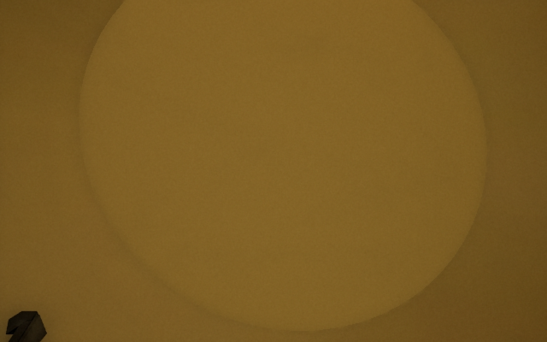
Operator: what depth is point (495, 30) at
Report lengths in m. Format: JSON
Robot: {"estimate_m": 0.089}
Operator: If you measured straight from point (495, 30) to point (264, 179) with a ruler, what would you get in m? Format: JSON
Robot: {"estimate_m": 0.060}
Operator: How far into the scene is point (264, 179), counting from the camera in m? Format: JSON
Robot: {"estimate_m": 0.088}
